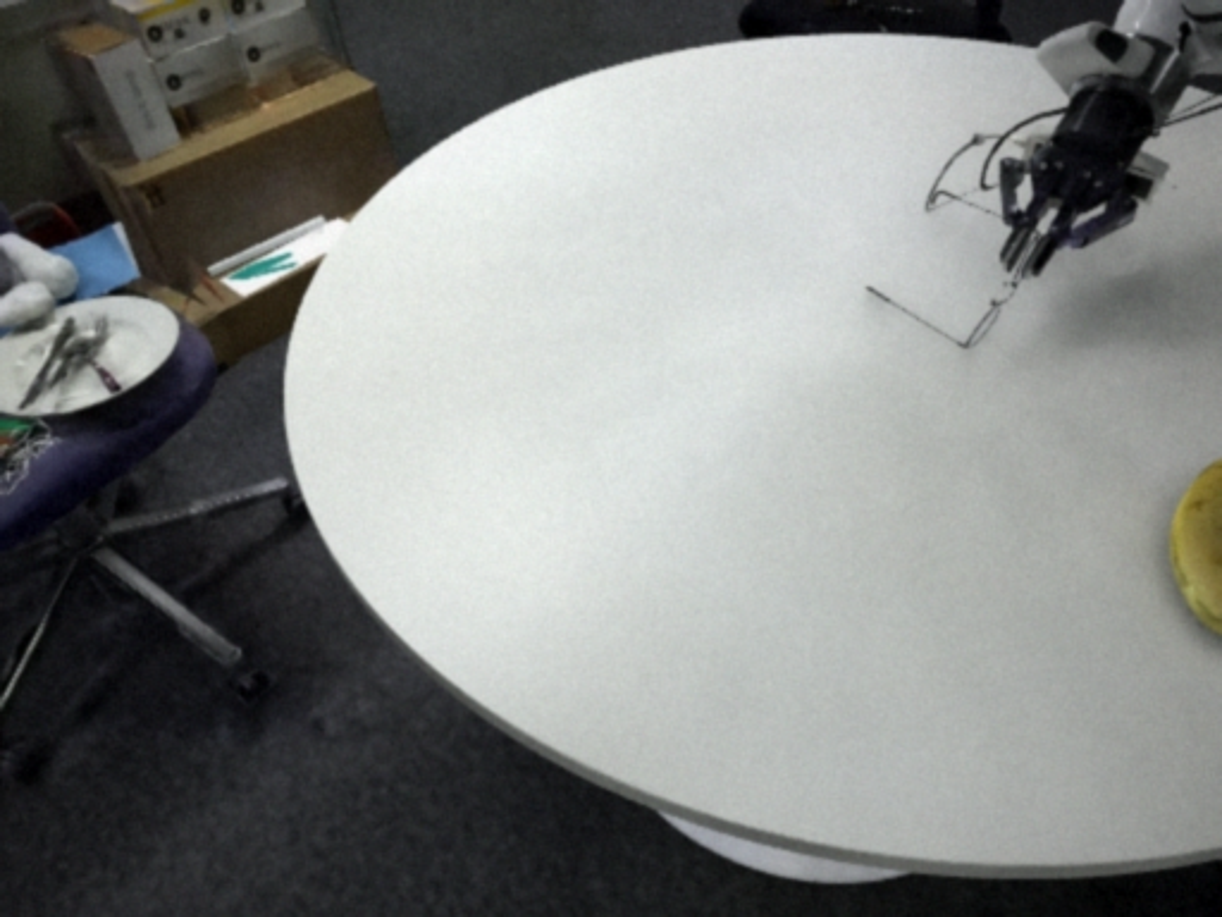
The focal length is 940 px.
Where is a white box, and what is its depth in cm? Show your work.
Position in the image: (170, 75)
Opposite edges: (157, 85), (238, 56)
Apparent size = √((238 − 157)² + (85 − 56)²) = 86 px
Real size ≈ 18.1 cm
Distance = focal length × real size ÷ apparent size = 940 × 18.1 ÷ 86 = 197.8 cm
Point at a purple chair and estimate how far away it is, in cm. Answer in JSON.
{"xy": [87, 538], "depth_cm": 149.6}
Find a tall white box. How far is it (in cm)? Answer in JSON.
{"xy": [115, 91], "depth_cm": 187.5}
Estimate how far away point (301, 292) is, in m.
2.17
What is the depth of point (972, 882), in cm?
124.2
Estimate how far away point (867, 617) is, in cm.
68.3
